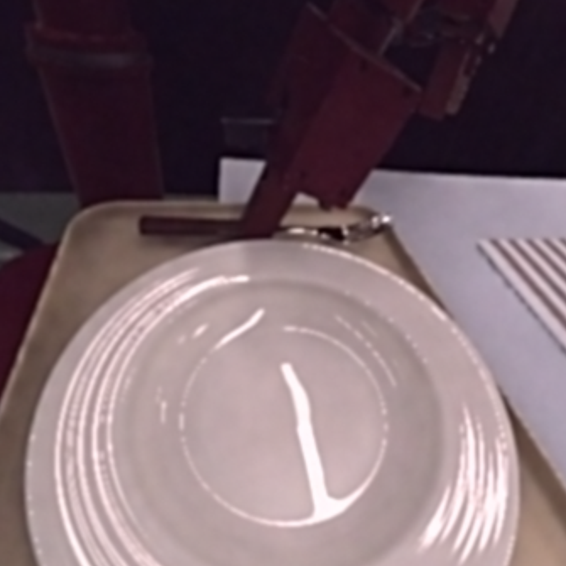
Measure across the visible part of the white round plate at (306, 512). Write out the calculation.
Actual span ≈ 18.9 cm
Edges: (25, 488), (518, 488)
Span in pixels = 518 - 25 = 493 px
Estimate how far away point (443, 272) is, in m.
0.328
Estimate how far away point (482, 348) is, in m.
0.266
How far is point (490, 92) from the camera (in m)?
1.528
